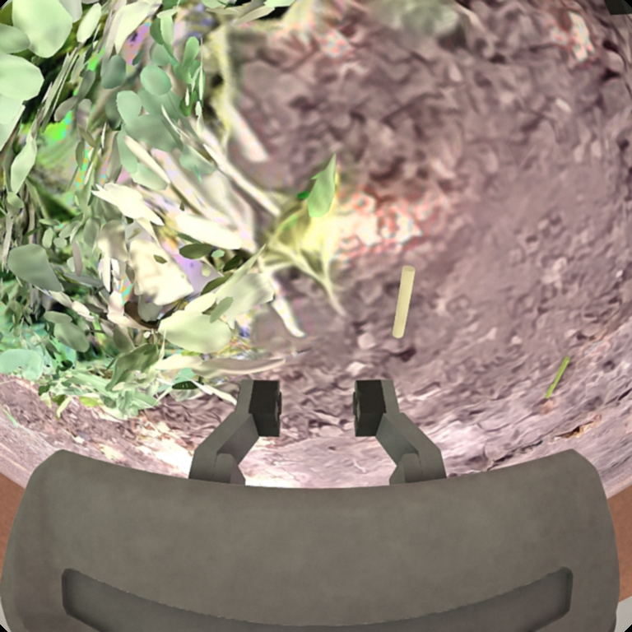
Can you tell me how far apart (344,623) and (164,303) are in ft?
0.57

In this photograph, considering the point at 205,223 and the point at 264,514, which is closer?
the point at 264,514

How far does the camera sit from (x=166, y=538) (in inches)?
2.27

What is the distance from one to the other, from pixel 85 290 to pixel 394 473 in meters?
0.26

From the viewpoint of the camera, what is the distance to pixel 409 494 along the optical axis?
0.230ft

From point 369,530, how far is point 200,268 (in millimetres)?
184

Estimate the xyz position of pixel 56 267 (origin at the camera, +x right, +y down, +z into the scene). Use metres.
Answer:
(-0.201, -0.038, 0.173)

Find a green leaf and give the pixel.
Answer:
(100,387)

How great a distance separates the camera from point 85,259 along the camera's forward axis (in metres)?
0.17

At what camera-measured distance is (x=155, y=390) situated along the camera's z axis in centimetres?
20.1

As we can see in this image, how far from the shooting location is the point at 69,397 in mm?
285

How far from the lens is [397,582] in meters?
0.05

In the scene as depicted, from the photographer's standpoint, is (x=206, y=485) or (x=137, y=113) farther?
(x=137, y=113)

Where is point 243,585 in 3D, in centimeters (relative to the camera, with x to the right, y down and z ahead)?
(-1.7, 6.4, 5.1)

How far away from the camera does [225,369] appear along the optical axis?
0.695ft

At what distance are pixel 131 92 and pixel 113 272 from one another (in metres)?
0.11

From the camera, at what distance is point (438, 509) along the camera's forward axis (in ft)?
0.21

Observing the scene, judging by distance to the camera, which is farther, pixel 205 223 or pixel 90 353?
pixel 90 353
